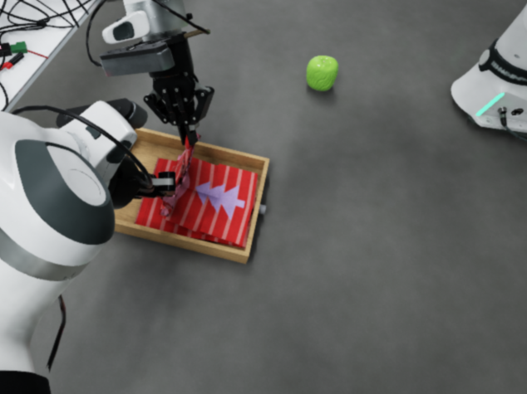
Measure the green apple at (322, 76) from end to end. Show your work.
Actual span ≈ 8.0 cm
Edge pixels: (322, 55), (322, 91)
Span in the image = 91 - 55 = 36 px
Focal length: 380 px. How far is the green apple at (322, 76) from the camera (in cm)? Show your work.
Depth = focal length * actual span / span in the image = 380 * 8.0 / 36 = 84.4 cm
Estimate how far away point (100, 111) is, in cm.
42.9
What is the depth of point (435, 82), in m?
0.994
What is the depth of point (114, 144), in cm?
41.2
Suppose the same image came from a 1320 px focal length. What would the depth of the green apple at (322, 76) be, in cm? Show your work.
Depth = focal length * actual span / span in the image = 1320 * 8.0 / 36 = 293.3 cm
